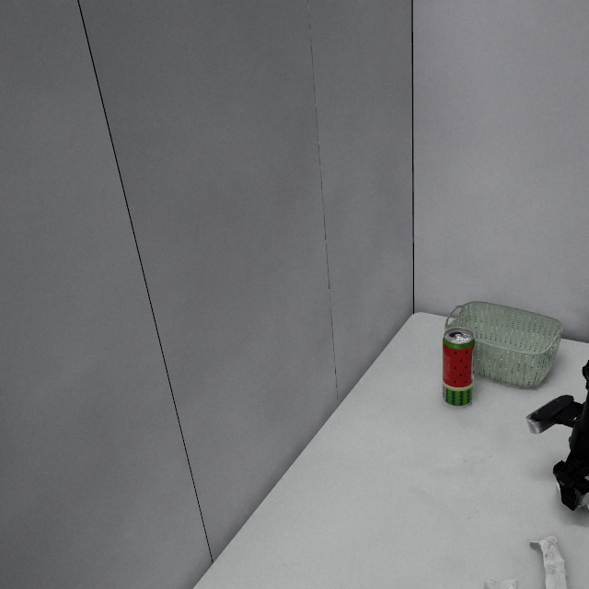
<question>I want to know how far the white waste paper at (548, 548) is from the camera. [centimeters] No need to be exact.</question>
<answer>85 cm</answer>
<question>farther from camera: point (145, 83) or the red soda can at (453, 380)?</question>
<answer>The red soda can at (453, 380)</answer>
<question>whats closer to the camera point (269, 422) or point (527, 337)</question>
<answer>Point (269, 422)</answer>
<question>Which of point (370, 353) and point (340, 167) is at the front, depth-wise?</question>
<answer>Point (340, 167)</answer>
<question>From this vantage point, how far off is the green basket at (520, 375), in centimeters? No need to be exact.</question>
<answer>117 cm</answer>
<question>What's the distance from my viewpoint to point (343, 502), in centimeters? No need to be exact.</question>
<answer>99 cm</answer>
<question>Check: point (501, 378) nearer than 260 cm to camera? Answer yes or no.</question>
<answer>Yes</answer>
